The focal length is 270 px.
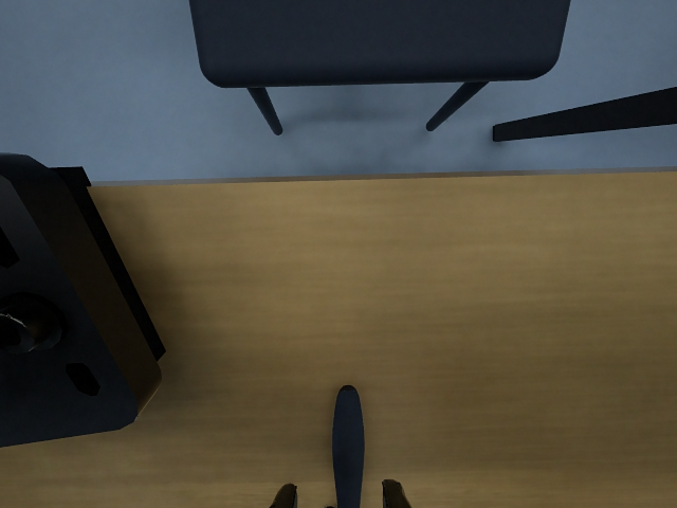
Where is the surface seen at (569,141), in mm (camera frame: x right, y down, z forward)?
(648, -316, 765)

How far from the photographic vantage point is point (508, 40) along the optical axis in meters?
0.301

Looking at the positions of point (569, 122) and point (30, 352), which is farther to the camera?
point (569, 122)

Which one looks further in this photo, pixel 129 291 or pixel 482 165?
pixel 482 165

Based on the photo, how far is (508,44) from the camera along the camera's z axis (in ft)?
0.991

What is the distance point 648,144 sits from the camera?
770 mm

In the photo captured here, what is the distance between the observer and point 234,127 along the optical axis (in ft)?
2.443

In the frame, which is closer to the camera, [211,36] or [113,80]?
[211,36]

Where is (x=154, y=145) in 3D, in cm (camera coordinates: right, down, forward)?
(-51.0, -30.1, 75.8)

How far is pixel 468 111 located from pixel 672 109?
0.441m

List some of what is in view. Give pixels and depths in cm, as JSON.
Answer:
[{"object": "dark blue knife", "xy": [345, 416], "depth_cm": 10.3}]

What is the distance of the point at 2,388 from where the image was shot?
0.220 ft

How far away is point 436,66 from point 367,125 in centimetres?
45.8

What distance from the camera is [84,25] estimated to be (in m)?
0.666

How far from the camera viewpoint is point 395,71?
314 millimetres

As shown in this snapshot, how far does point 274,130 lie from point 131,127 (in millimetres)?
403

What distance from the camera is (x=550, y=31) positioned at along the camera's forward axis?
29.8cm

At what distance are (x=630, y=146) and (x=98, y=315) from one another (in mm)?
1175
